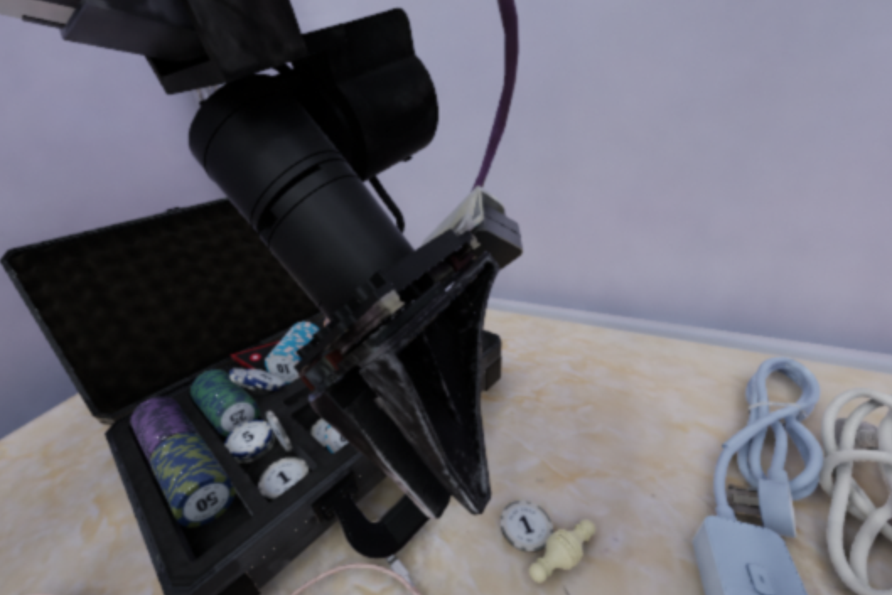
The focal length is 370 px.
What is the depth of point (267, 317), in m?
0.45
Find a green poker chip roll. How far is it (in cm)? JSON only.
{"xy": [216, 403], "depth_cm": 32.9}
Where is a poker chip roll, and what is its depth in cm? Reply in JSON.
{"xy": [196, 476], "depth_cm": 26.2}
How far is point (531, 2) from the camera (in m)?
0.38
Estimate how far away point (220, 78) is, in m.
0.13
